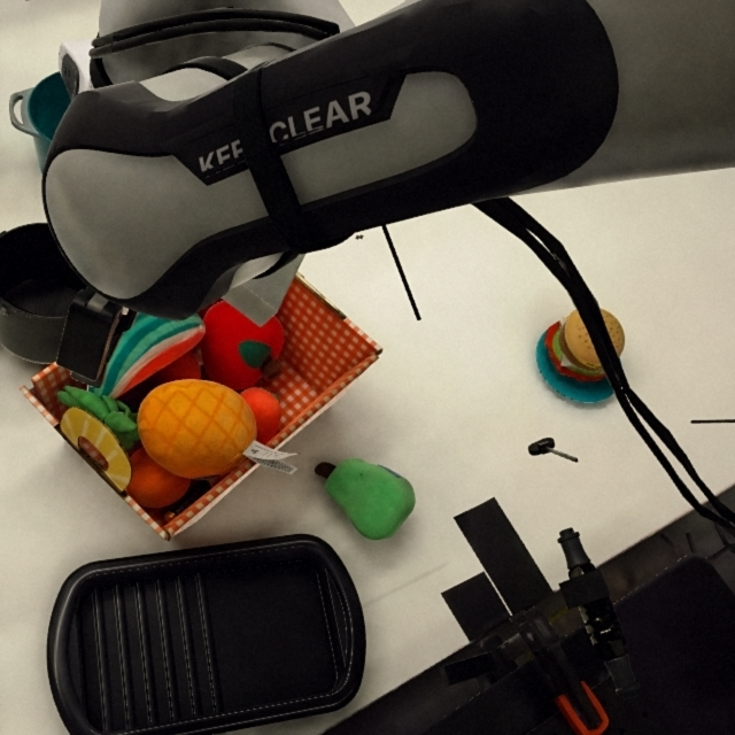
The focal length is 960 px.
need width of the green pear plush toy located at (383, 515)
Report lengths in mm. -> 54
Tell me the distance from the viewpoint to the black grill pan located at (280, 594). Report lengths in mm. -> 847
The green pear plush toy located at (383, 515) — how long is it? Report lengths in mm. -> 81
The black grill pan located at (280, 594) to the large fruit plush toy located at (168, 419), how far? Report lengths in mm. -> 195
